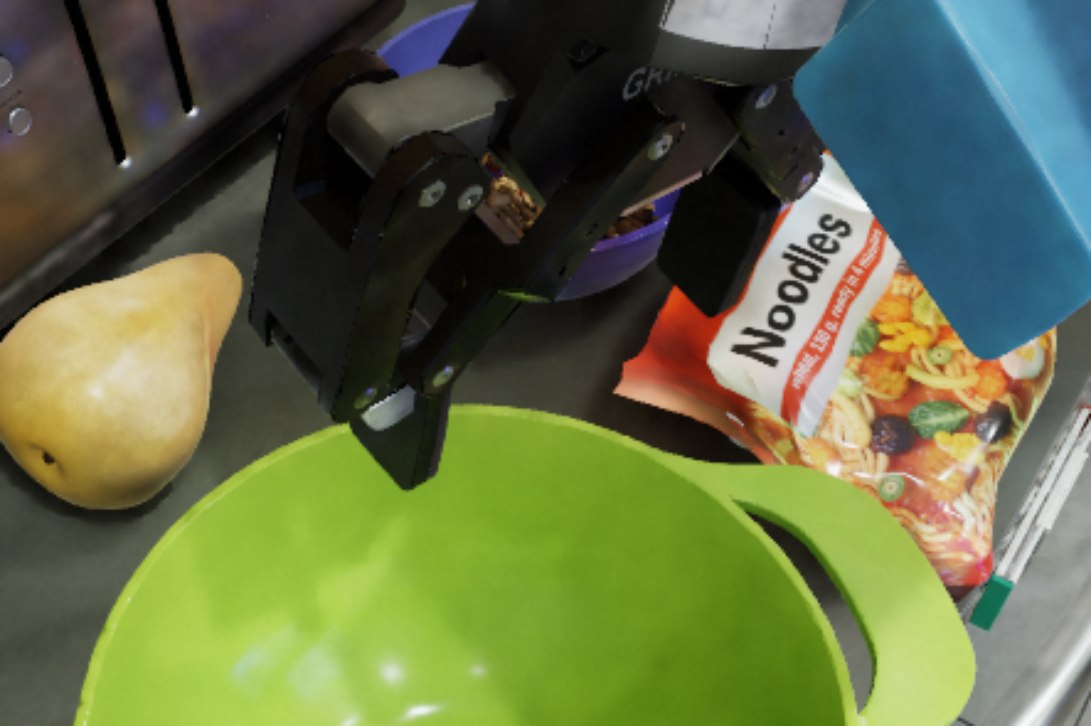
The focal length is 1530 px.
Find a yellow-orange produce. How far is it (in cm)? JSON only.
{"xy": [82, 375], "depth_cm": 46.4}
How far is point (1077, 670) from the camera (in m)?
0.58
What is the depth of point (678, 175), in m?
0.29
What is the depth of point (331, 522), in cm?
44.0
